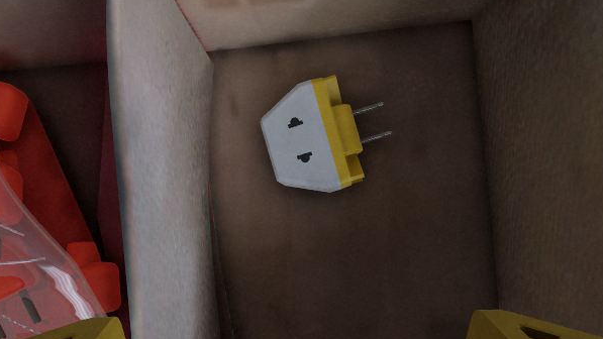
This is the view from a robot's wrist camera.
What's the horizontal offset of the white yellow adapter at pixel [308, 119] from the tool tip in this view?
Right by 0.011 meters
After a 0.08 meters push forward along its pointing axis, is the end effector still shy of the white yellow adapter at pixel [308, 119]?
Yes
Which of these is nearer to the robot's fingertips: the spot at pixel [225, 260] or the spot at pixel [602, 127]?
The spot at pixel [602, 127]
